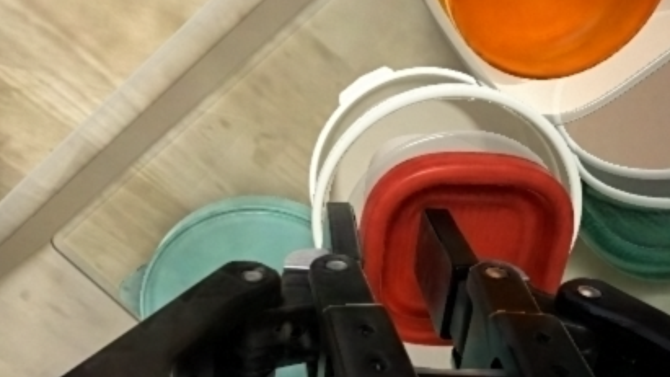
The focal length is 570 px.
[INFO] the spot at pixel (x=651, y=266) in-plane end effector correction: right by 9.4 cm; down by 1.9 cm
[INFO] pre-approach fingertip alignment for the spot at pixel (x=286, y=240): left by 3.2 cm; down by 4.2 cm
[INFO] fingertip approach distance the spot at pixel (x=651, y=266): 1.4 cm
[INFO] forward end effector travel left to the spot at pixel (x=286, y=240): 8.2 cm
